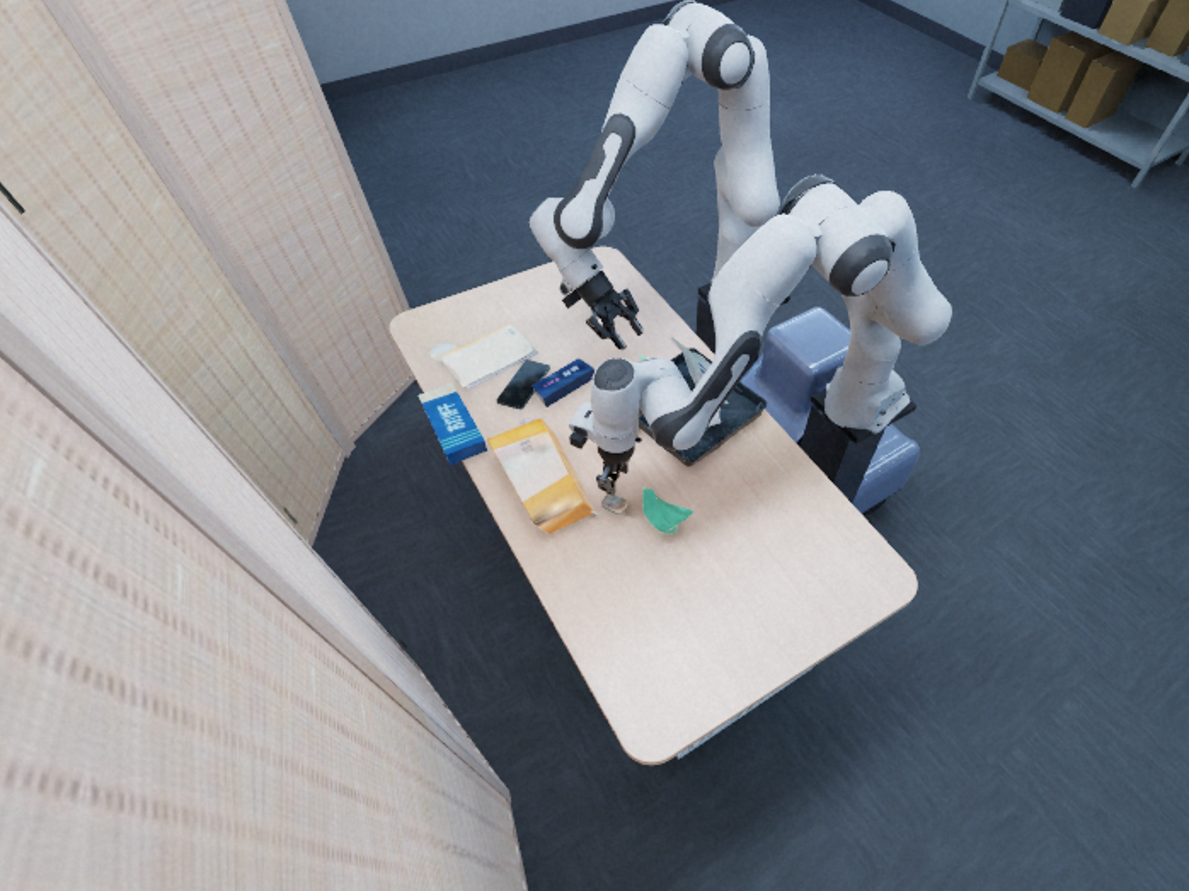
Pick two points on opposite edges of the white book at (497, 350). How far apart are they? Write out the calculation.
Actual span ≈ 21.5 cm
Edge pixels: (451, 374), (524, 337)
Span in pixels = √((524 − 451)² + (374 − 337)²) = 82 px
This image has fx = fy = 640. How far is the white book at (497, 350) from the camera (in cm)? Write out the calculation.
Depth = focal length × actual span / span in pixels = 640 × 21.5 / 82 = 167.8 cm
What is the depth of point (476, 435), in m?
1.468
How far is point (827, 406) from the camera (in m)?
1.587
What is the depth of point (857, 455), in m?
1.663
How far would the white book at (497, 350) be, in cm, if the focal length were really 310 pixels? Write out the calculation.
Depth = focal length × actual span / span in pixels = 310 × 21.5 / 82 = 81.3 cm
